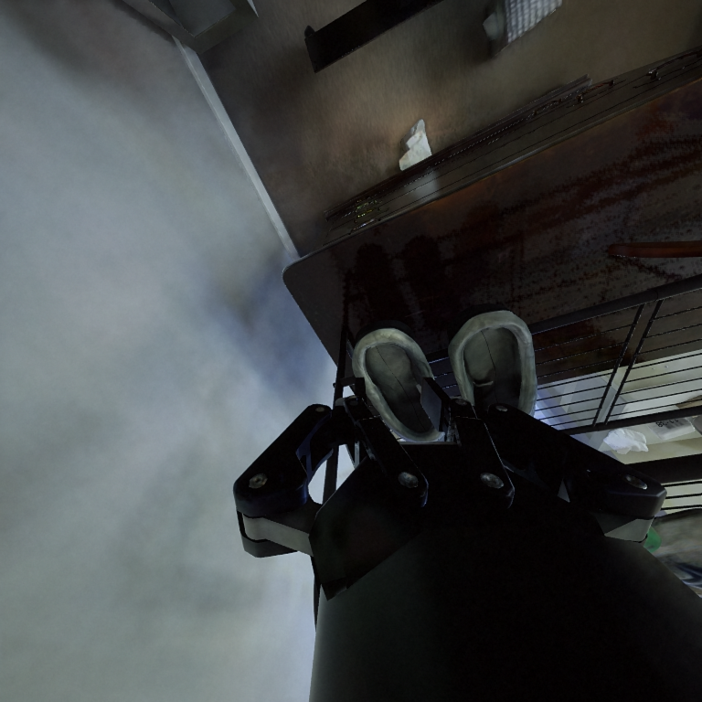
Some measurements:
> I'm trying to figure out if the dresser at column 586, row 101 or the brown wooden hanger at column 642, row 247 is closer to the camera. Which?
The brown wooden hanger.
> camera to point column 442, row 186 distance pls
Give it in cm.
46.3 centimeters or so.
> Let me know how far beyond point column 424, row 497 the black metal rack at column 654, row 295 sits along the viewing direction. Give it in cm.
Estimated 18.7 centimeters.
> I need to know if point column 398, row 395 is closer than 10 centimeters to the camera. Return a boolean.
false
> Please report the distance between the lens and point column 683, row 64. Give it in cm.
Point column 683, row 64 sits about 38.7 centimeters away.
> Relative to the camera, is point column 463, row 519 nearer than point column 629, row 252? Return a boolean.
true
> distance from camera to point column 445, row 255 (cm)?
Approximately 36.9 centimeters.
